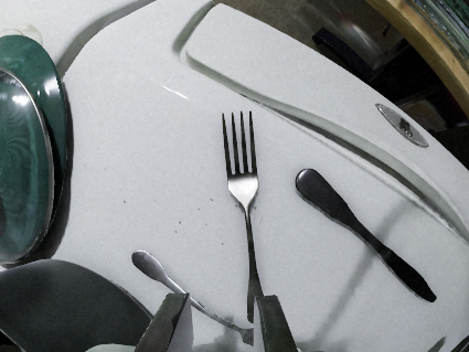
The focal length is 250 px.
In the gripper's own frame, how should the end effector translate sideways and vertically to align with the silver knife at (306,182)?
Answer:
59 millimetres right and 34 millimetres up
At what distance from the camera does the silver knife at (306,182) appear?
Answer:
around 179 millimetres
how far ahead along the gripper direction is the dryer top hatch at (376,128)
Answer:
around 162 millimetres
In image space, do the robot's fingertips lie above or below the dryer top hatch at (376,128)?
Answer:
below
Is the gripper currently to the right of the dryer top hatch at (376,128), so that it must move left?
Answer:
nope
